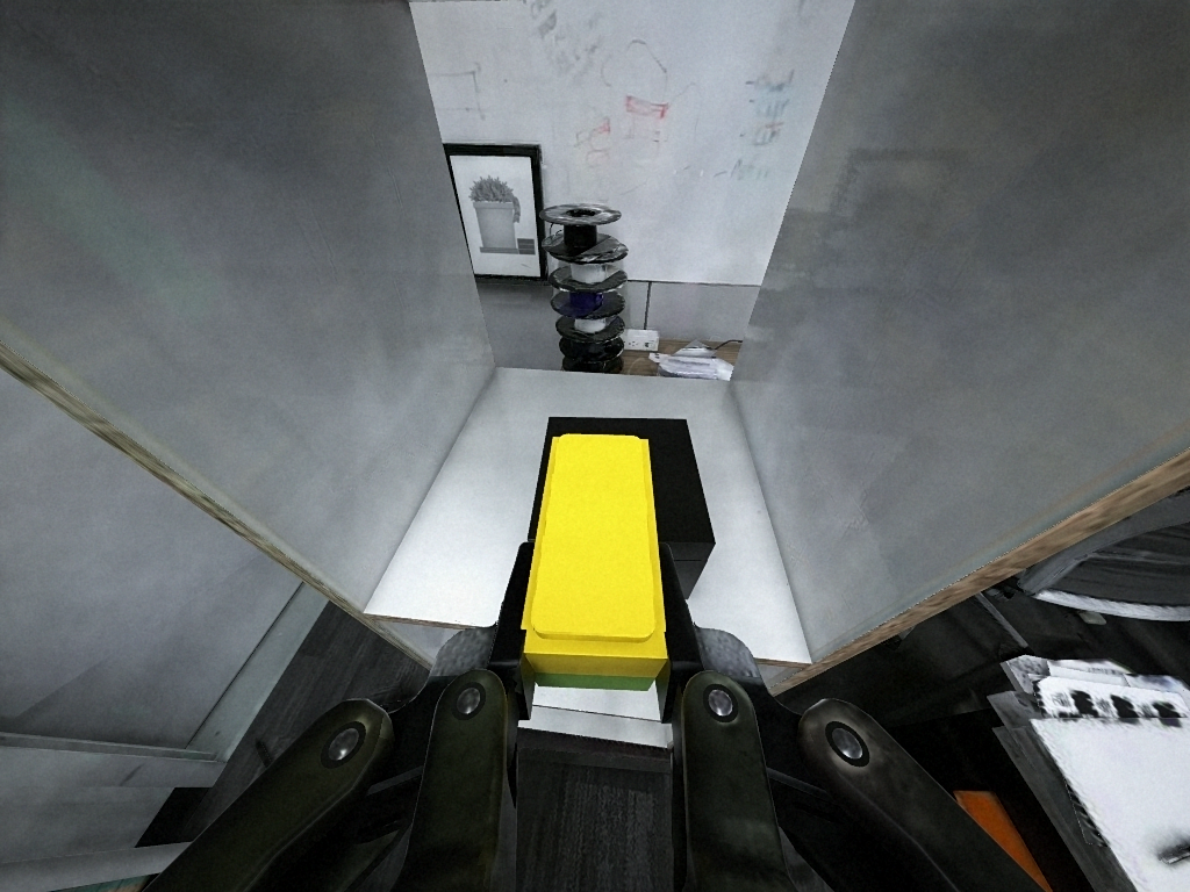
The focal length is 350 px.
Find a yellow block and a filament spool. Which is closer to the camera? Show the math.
Yellow block: pixel (595, 526), depth ≈ 8.9 cm
Filament spool: pixel (565, 300), depth ≈ 97.9 cm
Compare the depths: 8.9 < 97.9
Closer: yellow block
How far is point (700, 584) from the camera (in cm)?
24.5
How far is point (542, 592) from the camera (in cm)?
7.7
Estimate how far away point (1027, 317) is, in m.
0.110
